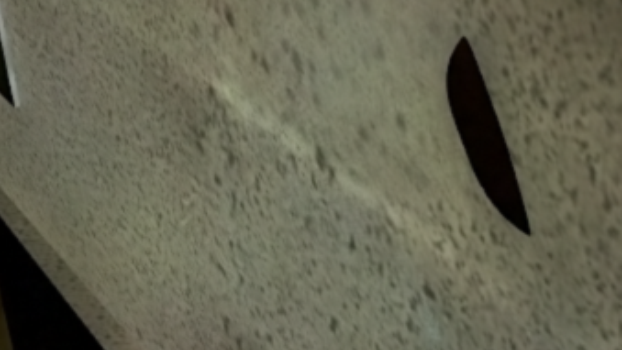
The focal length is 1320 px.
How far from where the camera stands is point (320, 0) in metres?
0.662

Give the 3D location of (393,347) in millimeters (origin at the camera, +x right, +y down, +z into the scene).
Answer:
(45, 93, 716)

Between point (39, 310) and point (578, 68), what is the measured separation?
1007mm

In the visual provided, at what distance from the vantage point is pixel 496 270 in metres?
0.598

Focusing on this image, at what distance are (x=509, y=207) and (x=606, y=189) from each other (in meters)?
0.065

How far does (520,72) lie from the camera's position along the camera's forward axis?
53.2 centimetres

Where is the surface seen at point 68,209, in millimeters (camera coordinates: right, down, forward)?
(-223, 32, 1219)

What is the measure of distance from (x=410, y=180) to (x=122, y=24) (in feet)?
1.183

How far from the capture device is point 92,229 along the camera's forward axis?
1.170 meters

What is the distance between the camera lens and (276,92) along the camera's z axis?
74.3 cm

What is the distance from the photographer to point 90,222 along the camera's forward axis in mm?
1167

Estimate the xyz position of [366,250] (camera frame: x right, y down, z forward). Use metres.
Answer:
(0.029, 0.040, 0.707)

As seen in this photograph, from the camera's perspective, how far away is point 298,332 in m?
0.828

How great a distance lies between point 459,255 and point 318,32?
14.0cm

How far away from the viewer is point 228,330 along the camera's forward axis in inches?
37.04

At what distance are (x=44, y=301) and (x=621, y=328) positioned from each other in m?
0.936

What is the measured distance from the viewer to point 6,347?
159.7cm

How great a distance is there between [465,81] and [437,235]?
10.1cm
